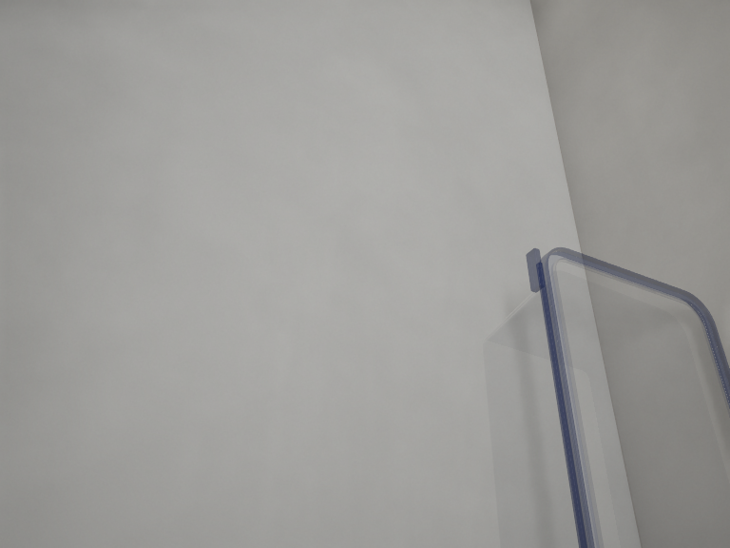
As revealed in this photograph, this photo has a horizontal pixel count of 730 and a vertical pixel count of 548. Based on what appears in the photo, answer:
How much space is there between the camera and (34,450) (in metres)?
0.23

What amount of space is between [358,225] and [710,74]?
0.24 m

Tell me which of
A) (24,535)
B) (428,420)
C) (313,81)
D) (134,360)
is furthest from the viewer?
(313,81)

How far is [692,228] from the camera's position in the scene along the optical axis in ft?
1.27

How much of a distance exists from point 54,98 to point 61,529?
19.4 centimetres

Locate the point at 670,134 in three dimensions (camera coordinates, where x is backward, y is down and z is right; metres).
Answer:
(-0.424, -0.088, 0.193)

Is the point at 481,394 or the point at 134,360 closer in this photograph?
the point at 134,360

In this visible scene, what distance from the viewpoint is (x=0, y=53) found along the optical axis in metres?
0.31

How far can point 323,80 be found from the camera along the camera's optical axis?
1.375ft

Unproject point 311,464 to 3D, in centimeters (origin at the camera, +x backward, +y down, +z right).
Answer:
(-28.4, 8.1, -2.3)

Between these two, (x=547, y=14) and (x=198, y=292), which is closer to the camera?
(x=198, y=292)

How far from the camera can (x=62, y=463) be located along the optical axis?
0.779 ft

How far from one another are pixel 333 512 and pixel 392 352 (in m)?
0.09

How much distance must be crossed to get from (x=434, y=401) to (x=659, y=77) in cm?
27.8

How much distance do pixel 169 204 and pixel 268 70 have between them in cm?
12.5

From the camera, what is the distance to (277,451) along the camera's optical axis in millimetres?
280

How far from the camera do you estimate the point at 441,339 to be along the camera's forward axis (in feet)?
1.18

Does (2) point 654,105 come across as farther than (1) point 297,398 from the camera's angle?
Yes

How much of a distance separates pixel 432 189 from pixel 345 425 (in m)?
0.17

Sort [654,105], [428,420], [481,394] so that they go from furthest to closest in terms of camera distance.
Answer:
1. [654,105]
2. [481,394]
3. [428,420]

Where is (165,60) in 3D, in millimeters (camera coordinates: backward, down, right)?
(-361, -115, -107)

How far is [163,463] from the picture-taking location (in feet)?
0.83

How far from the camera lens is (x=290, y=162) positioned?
0.37m
